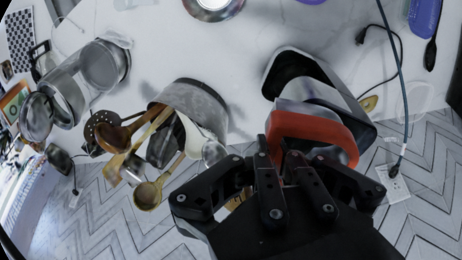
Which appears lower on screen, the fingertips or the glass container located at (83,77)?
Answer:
the fingertips
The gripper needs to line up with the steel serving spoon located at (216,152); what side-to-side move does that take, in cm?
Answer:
left by 6.6
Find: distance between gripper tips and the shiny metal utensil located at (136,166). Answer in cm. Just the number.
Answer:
31.4
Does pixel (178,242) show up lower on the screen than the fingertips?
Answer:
yes
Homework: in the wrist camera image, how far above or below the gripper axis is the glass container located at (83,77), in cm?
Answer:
up by 7.5
